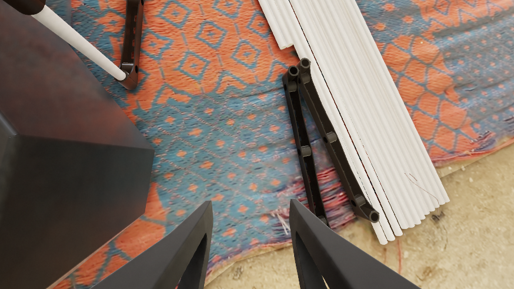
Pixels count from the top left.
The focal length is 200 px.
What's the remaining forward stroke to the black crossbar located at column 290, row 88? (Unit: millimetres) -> 279 mm
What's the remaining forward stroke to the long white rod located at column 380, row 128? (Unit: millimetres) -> 275 mm
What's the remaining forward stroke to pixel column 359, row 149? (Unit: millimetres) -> 251 mm
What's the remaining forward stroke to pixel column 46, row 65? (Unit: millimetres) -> 108 mm
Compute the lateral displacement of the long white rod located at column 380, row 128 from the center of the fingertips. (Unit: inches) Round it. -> Right: 10 in
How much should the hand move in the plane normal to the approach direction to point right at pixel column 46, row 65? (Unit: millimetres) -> Left: 177 mm; up: 63 mm
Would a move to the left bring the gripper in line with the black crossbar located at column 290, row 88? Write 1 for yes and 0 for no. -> 0
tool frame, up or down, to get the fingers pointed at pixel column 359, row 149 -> Down
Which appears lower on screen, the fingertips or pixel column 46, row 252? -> Pixel column 46, row 252
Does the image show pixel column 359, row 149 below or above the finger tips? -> Above
